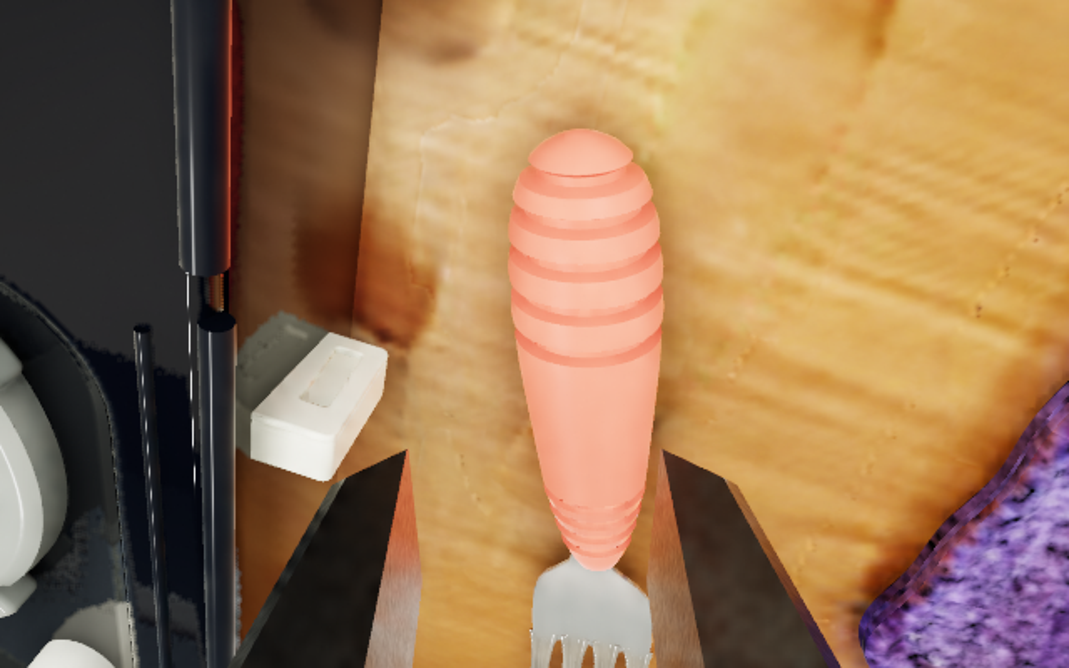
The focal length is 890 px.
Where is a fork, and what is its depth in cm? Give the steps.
Position in the image: (580, 354)
Opposite edges: (526, 398), (656, 398)
Apparent size = 656 − 526 = 130 px
Actual size ≈ 2.2 cm
Depth = focal length × actual size ÷ apparent size = 890 × 2.2 ÷ 130 = 15.1 cm
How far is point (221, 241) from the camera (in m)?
0.109
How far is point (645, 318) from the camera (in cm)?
13.5
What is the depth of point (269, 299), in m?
0.131
